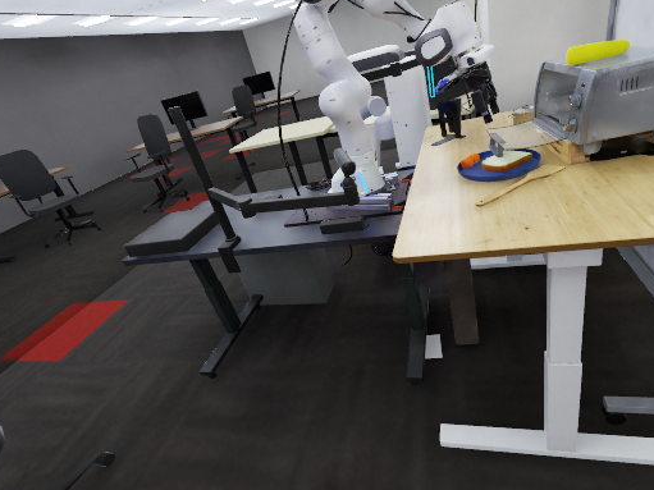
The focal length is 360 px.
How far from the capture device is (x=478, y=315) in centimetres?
171.9

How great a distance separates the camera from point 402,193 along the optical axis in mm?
1352

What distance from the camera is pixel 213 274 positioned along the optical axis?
6.197 feet

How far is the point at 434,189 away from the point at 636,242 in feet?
1.778

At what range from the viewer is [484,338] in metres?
1.587

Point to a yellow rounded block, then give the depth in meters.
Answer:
(614, 49), 0.893 meters

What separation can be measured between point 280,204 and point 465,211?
486 millimetres

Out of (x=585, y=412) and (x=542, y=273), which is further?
(x=542, y=273)

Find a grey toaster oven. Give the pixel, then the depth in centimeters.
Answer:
(577,105), 88.3 centimeters

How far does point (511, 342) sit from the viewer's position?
152.6 cm

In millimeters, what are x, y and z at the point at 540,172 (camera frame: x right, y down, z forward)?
(605, -206, 980)

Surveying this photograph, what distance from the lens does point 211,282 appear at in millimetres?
1875

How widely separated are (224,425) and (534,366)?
4.312 ft

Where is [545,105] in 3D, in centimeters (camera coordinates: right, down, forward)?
(75.2, -47.8, 118.7)

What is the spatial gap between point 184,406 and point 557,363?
1.588m

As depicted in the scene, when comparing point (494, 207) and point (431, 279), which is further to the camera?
point (431, 279)

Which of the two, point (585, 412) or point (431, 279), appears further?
point (431, 279)

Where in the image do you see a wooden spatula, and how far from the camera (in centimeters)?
(536,173), 97.8 centimeters

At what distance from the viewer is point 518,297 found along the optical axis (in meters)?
1.745

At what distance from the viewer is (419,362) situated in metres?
1.471

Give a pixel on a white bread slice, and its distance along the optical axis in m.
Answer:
(494,161), 1.093 m

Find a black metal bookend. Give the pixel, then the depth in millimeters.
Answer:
(442, 106), 1486 millimeters
